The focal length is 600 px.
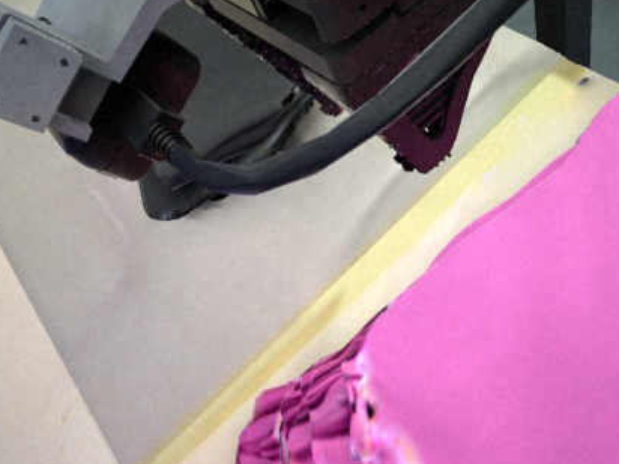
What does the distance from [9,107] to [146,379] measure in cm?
27.0

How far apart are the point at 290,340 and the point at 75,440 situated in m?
0.146

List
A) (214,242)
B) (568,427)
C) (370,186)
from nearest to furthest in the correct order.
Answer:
(568,427), (370,186), (214,242)

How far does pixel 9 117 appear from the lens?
130 millimetres

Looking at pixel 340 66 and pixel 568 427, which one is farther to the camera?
pixel 568 427

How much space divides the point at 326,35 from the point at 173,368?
0.274m

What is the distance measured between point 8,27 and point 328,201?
0.267m

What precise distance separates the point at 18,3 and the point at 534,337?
615 millimetres

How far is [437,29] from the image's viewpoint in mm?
156

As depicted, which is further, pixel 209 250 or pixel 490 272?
pixel 209 250

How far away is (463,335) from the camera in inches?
10.57

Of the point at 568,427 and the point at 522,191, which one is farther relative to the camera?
the point at 522,191

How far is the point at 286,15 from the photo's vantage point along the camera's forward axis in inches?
6.37

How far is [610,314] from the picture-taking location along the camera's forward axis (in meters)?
0.241

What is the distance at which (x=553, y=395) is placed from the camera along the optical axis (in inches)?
9.33

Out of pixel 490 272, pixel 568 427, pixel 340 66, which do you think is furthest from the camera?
pixel 490 272

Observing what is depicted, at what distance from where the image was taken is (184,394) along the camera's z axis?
35.6 centimetres

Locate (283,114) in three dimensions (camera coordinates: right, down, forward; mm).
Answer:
(-17, -76, 396)

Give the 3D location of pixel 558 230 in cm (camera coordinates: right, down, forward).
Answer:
(11.7, -0.1, 27.9)

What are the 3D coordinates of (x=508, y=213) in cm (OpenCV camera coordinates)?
(10.0, -0.9, 29.8)

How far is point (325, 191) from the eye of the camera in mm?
384

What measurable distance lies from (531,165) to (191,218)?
22.1 cm

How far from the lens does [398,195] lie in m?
0.362
